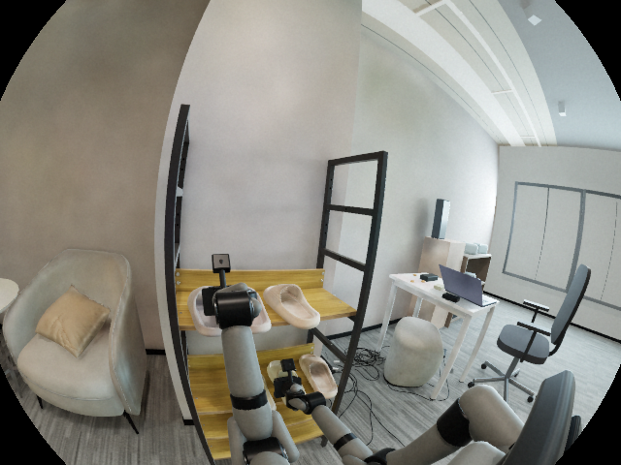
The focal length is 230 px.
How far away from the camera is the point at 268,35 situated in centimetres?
70.8

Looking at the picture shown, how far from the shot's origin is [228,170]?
0.766m

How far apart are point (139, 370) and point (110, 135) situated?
4.518ft

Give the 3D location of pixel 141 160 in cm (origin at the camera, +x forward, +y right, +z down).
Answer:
(110.1, -102.6, -43.8)

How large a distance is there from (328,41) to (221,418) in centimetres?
174.0

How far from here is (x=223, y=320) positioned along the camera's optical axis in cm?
32.6

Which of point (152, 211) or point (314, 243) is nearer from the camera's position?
point (314, 243)

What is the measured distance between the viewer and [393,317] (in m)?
2.348

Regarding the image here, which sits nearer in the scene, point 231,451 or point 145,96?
point 231,451

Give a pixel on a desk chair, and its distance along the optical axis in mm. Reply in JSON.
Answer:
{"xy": [535, 347], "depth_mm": 934}

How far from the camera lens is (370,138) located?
1.801m

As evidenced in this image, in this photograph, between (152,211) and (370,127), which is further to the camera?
(370,127)

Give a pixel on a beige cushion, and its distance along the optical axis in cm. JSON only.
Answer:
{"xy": [68, 312], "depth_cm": 65.5}

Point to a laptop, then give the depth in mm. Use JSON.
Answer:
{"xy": [458, 283], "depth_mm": 1257}

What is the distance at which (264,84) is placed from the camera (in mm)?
756

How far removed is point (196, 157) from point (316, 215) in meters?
0.522

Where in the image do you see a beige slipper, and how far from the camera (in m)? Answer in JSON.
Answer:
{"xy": [294, 306], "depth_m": 0.696}

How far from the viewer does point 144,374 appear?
0.901m

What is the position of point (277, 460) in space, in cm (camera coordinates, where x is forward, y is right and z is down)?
(21.8, -4.9, 33.2)

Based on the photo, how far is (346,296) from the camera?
1970 mm

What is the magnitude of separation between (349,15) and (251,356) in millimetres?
1481

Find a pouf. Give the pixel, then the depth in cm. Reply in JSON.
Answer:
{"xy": [410, 336], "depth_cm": 137.9}
